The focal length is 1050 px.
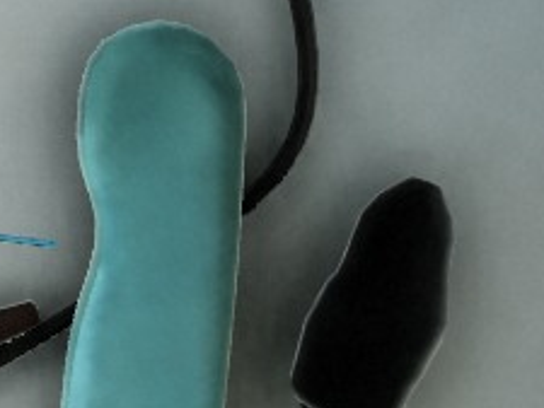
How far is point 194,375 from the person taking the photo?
0.162 metres

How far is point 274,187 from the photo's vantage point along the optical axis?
17.9 cm

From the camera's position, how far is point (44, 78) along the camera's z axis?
0.568 feet

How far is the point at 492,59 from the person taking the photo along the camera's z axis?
0.611ft

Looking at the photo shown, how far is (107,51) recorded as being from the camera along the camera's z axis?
0.154 metres

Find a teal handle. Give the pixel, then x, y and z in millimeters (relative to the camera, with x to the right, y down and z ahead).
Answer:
(153, 100), at (-17, -15, 154)

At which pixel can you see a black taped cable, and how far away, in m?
[400, 298], 0.165 m

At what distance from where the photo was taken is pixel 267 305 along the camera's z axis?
18.6 centimetres

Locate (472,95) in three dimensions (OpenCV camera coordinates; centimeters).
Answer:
(3.3, -1.8, 18.7)

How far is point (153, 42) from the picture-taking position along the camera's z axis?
15.4 centimetres

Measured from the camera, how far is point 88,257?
179 millimetres

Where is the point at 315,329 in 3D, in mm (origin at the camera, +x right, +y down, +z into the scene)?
(7, 20, 169)
